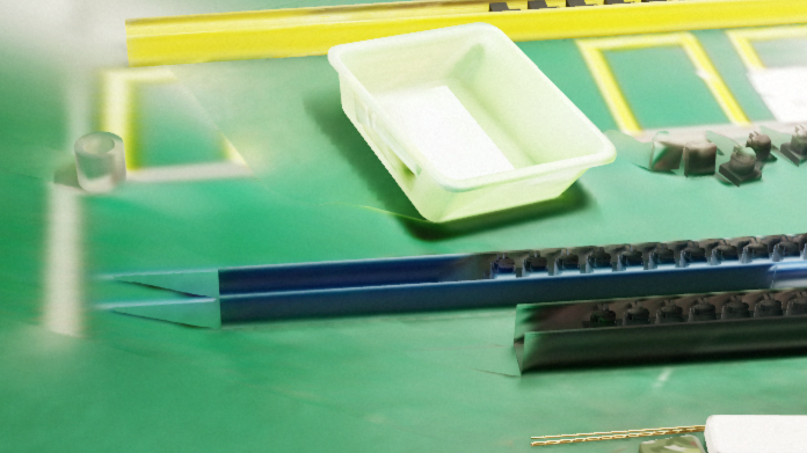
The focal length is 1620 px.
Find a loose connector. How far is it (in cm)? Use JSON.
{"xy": [705, 160], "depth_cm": 231.5}
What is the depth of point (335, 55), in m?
2.362
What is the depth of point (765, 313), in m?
2.005
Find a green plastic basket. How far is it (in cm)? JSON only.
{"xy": [565, 141], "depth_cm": 228.4}
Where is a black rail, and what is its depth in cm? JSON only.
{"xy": [647, 319], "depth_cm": 197.9}
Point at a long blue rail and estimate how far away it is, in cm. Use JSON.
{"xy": [275, 298], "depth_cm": 201.3}
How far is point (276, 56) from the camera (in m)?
2.540
